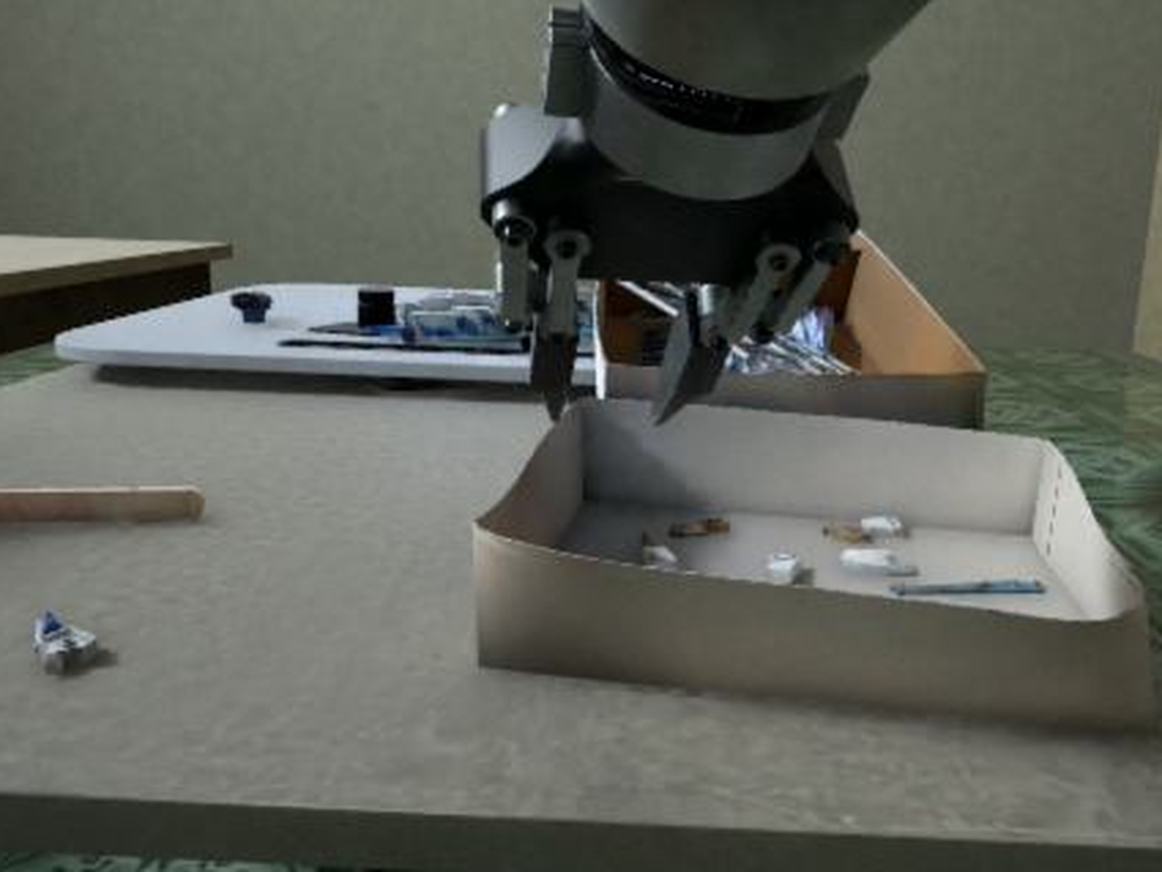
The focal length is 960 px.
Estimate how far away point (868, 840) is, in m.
0.24
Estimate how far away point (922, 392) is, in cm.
47.8
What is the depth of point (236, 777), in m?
0.25
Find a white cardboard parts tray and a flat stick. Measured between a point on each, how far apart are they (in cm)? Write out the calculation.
White cardboard parts tray: at (561, 569), depth ≈ 29.1 cm
Flat stick: at (192, 507), depth ≈ 43.0 cm
Gap in the image plane ≈ 18.4 cm
Depth gap = 43.0 - 29.1 = 13.9 cm
Straight-line distance = √(gap in the image plane² + depth gap²) = √(18.4² + 13.9²) = 23.1 cm
